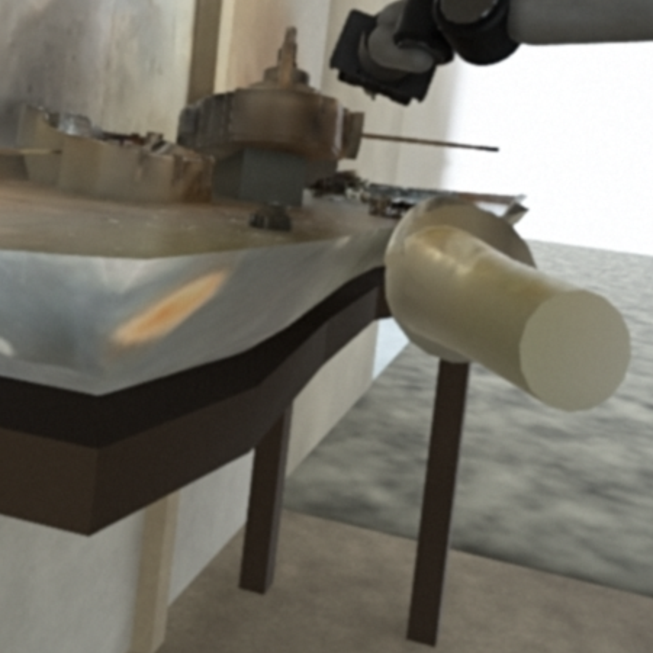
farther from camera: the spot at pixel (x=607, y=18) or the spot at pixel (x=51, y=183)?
The spot at pixel (x=51, y=183).
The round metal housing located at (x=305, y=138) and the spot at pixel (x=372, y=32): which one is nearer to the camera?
The spot at pixel (x=372, y=32).
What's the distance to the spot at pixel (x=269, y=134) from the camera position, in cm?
About 100.0 cm.
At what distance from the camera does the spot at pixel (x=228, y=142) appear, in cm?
About 102.8 cm.
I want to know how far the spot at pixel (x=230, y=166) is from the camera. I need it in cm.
About 109.0 cm.
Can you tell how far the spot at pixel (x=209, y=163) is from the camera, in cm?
About 94.7 cm.
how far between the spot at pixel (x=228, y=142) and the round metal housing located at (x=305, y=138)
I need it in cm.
About 9.6 cm.
